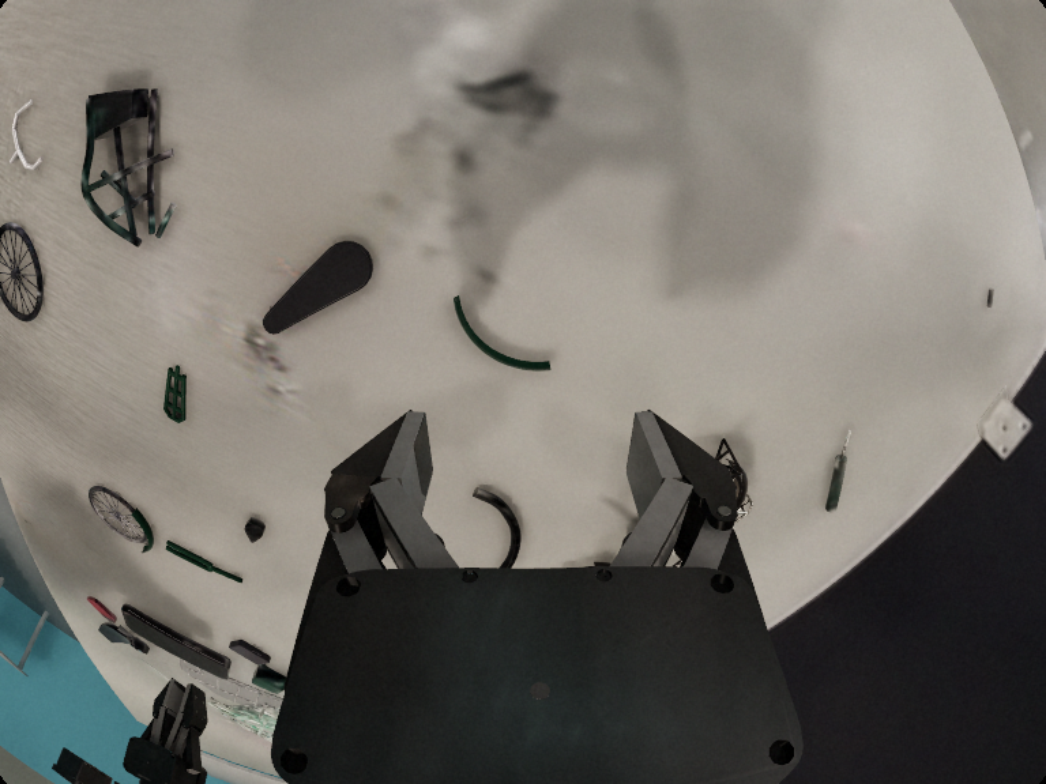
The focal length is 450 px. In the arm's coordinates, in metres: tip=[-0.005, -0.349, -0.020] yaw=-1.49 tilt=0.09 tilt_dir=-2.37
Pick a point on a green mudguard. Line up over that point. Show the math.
Green mudguard: at (530, 366)
Spot straight below the gripper: (522, 364)
Error right in the picture ≈ 0.004 m
Error up in the picture ≈ 0.001 m
Picture right, in the arm's axes = (cos(yaw), sin(yaw)) = (cos(-1.49), sin(-1.49)) = (0.081, -0.997)
Picture up, in the arm's axes = (-sin(yaw), cos(yaw)) = (0.997, 0.081)
Move = error right × picture right + error up × picture up = 0.004 × (0.081, -0.997) + 0.001 × (0.997, 0.081) = (0.001, -0.004) m
New position = tip + move = (-0.005, -0.349) + (0.001, -0.004) = (-0.004, -0.353) m
Distance to move = √(0.001² + (-0.004)²) = 0.004 m
Already lined up (within 0.02 m)? 0.004 < 0.02, so yes
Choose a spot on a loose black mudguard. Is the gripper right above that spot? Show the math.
Loose black mudguard: at (518, 538)
Spot straight below the gripper: (522, 364)
Error right in the picture ≈ -0.002 m
Error up in the picture ≈ -0.117 m
Picture right, in the arm's axes = (cos(yaw), sin(yaw)) = (cos(-1.49), sin(-1.49)) = (0.081, -0.997)
Picture up, in the arm's axes = (-sin(yaw), cos(yaw)) = (0.997, 0.081)
Move = error right × picture right + error up × picture up = -0.002 × (0.081, -0.997) + (-0.117) × (0.997, 0.081) = (-0.117, -0.007) m
New position = tip + move = (-0.005, -0.349) + (-0.117, -0.007) = (-0.122, -0.356) m
Distance to move = √((-0.117)² + (-0.007)²) = 0.117 m
Lined up (within 0.02 m)? 0.117 ≥ 0.02, so no
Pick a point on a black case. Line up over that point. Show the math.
Black case: at (316, 283)
Spot straight below the gripper: (522, 364)
Error right in the picture ≈ -0.089 m
Error up in the picture ≈ 0.046 m
Picture right, in the arm's axes = (cos(yaw), sin(yaw)) = (cos(-1.49), sin(-1.49)) = (0.081, -0.997)
Picture up, in the arm's axes = (-sin(yaw), cos(yaw)) = (0.997, 0.081)
Move = error right × picture right + error up × picture up = -0.089 × (0.081, -0.997) + 0.046 × (0.997, 0.081) = (0.039, 0.092) m
New position = tip + move = (-0.005, -0.349) + (0.039, 0.092) = (0.034, -0.257) m
Distance to move = √(0.039² + 0.092²) = 0.100 m
Already lined up (within 0.02 m)? 0.100 ≥ 0.02, so no
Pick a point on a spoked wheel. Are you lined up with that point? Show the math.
Spoked wheel: at (120, 516)
Spot straight below the gripper: (522, 364)
Error right in the picture ≈ -0.335 m
Error up in the picture ≈ -0.123 m
Picture right, in the arm's axes = (cos(yaw), sin(yaw)) = (cos(-1.49), sin(-1.49)) = (0.081, -0.997)
Picture up, in the arm's axes = (-sin(yaw), cos(yaw)) = (0.997, 0.081)
Move = error right × picture right + error up × picture up = -0.335 × (0.081, -0.997) + (-0.123) × (0.997, 0.081) = (-0.150, 0.324) m
New position = tip + move = (-0.005, -0.349) + (-0.150, 0.324) = (-0.155, -0.025) m
Distance to move = √((-0.150)² + 0.324²) = 0.357 m
Lined up (within 0.02 m)? 0.357 ≥ 0.02, so no
